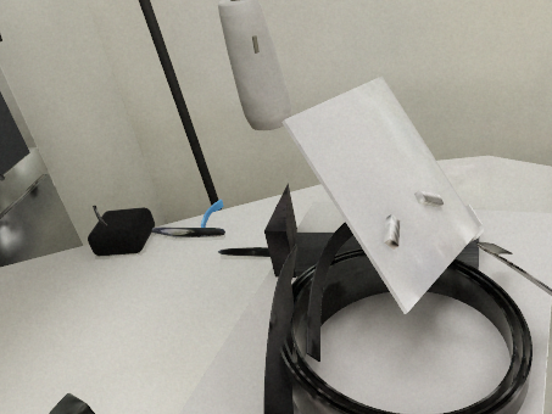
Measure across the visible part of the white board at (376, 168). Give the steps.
Real size: about 20.3 cm
Opposite edges: (331, 98), (442, 272)
Apparent size = sqrt((442 - 331)^2 + (272 - 98)^2) = 206 px
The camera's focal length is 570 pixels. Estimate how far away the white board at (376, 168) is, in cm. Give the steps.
Distance from the camera = focal length * real size / apparent size = 570 * 20.3 / 206 = 56.2 cm
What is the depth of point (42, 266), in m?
1.034
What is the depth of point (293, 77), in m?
1.804
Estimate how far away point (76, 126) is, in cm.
173.9
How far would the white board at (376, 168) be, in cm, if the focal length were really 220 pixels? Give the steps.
Distance from the camera = focal length * real size / apparent size = 220 * 20.3 / 206 = 21.7 cm
